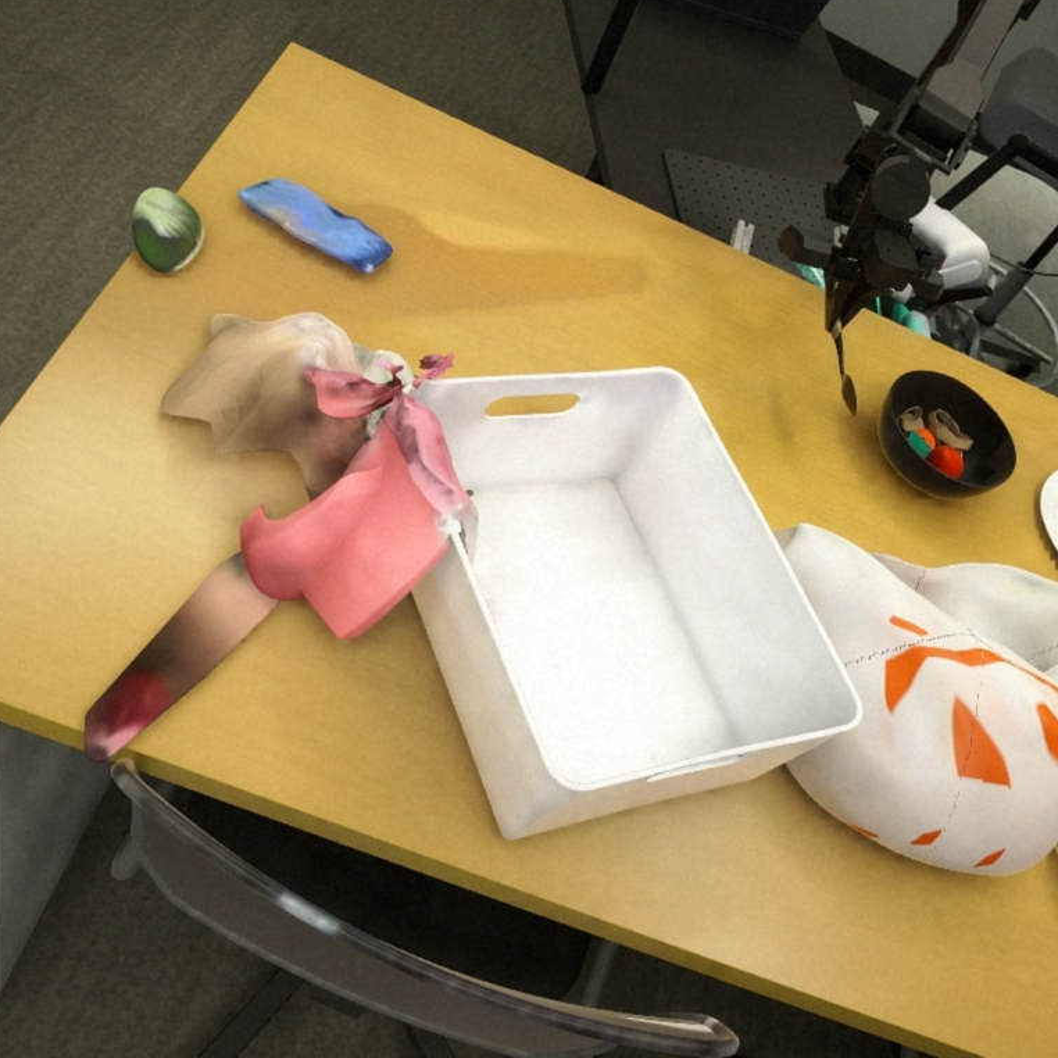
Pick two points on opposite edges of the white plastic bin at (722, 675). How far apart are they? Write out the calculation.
Real size ≈ 38.3 cm
Edges: (535, 375), (691, 794)
Apparent size = √((691 - 535)² + (794 - 375)²) = 447 px
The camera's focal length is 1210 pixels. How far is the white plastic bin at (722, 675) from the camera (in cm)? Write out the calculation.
Distance from the camera = focal length · real size / apparent size = 1210 · 38.3 / 447 = 103.7 cm
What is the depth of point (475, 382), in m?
1.018
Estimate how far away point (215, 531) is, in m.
1.026
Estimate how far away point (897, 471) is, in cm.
138.1
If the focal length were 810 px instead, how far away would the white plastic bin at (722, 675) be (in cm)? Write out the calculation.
Distance from the camera = focal length · real size / apparent size = 810 · 38.3 / 447 = 69.4 cm
